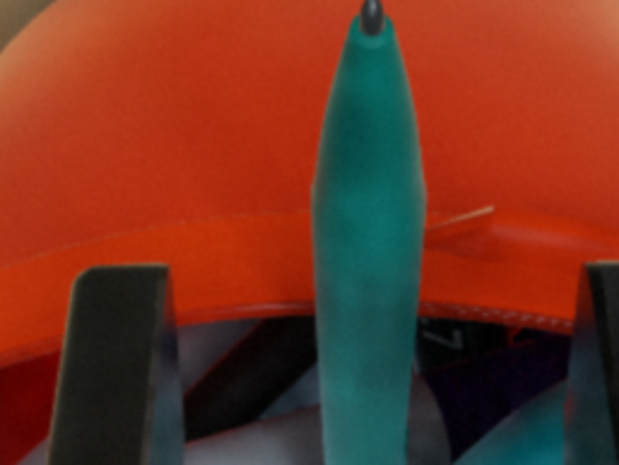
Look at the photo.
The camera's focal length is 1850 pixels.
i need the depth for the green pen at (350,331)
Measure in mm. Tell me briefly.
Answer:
Looks like 143mm.
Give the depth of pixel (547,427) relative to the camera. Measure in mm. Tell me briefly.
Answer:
About 168mm from the camera.
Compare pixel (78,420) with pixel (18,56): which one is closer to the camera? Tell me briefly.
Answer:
Pixel (78,420) is closest.
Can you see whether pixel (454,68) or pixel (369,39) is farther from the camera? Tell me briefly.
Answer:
Pixel (454,68), I'd say.
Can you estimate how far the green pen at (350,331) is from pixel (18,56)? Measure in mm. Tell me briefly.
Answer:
roughly 89mm
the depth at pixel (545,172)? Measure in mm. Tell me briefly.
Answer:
Maybe 177mm.
